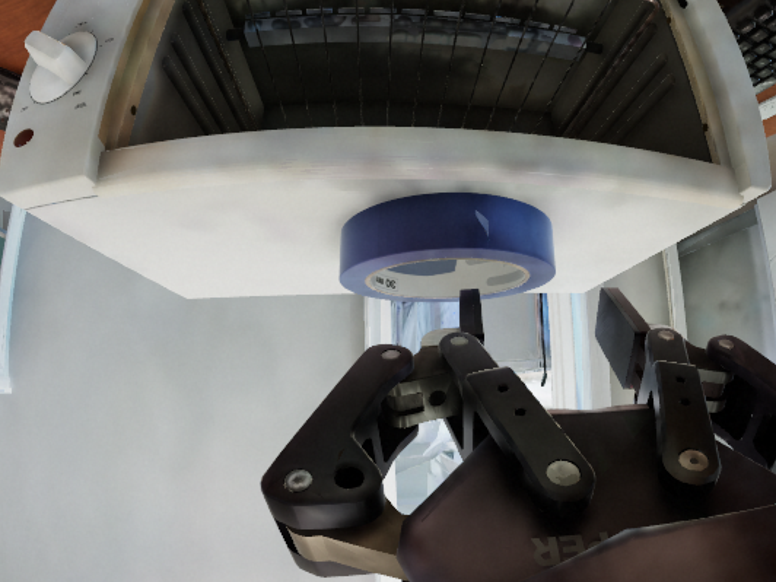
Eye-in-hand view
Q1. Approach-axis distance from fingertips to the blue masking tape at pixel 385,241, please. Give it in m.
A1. 0.023

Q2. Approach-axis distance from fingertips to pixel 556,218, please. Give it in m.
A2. 0.057

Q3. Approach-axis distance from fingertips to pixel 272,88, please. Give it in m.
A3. 0.241

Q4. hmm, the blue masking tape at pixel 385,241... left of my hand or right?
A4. left

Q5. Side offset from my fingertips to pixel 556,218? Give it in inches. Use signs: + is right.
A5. +0.7

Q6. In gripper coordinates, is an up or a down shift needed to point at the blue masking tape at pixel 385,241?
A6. up

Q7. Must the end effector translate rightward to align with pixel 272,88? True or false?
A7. false

